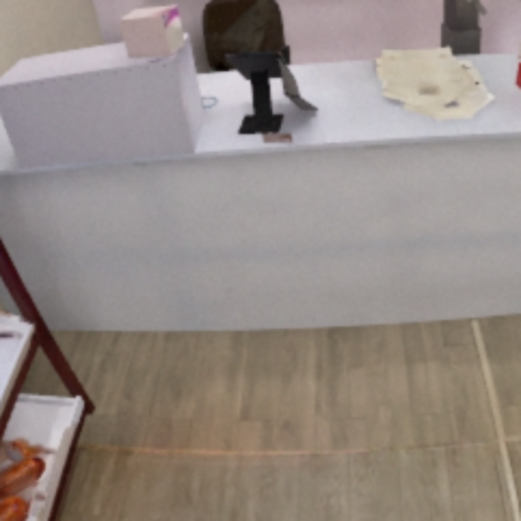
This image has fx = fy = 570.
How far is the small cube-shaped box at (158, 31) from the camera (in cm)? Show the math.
Physical span ≈ 17.5 cm
Opposite edges: (123, 36), (181, 28)
Apparent span = sqrt((181 - 123)^2 + (36 - 28)^2) = 59 px
Depth = focal length * physical span / apparent span = 570 * 17.5 / 59 = 169.1 cm
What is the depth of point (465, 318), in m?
2.17
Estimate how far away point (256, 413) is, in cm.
193.4
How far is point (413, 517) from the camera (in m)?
1.54
